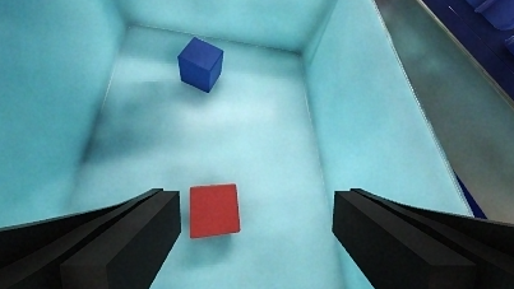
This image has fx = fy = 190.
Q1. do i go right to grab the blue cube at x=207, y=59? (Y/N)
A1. N

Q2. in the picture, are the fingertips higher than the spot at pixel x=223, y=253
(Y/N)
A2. Y

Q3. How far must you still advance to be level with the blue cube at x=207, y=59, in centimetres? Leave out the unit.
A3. 10.3

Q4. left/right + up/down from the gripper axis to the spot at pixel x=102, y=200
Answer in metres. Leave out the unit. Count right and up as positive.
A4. -0.118, -0.022

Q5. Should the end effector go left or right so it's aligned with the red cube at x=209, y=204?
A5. left

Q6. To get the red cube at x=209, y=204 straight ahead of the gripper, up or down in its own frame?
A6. down

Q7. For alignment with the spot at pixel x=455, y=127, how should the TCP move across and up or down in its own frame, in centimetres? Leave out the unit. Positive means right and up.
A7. 19.4, 3.3

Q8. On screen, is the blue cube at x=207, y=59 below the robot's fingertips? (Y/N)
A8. N

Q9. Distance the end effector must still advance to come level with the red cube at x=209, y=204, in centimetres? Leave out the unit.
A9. 3.6

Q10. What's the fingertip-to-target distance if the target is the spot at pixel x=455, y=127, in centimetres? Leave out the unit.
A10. 21.6

